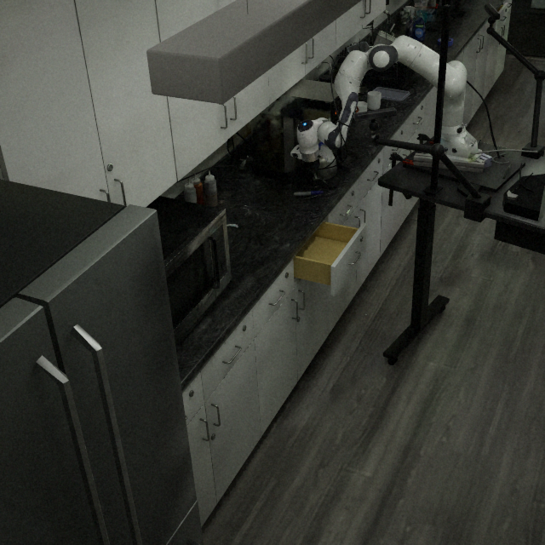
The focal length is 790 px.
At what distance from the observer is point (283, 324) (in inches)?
136.73

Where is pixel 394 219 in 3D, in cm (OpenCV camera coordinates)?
(74.8, -32.6, 481.9)

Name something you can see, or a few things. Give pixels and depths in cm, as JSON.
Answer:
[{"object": "base cabinet door", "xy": [277, 359], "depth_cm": 348.9}, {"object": "squeeze bottle", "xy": [211, 182], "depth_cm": 363.8}]

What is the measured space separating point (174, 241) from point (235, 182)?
1.174 m

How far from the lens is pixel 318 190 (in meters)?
3.805

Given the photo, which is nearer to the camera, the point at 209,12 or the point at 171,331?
the point at 171,331

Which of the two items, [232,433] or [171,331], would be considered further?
[232,433]

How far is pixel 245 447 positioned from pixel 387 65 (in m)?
1.719

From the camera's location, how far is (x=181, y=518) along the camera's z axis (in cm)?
237.0

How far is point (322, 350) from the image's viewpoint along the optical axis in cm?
416.6

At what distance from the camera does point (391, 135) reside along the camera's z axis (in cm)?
435.3

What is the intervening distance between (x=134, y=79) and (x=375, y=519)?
1.986 metres

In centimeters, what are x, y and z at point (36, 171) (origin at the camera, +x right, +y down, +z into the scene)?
(-66.9, -28.6, 222.9)

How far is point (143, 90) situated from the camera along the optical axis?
262.2cm

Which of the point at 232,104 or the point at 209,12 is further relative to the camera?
the point at 232,104

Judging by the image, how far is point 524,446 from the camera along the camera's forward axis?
3.542 metres

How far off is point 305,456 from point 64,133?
6.270ft

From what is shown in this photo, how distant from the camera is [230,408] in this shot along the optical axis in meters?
3.127
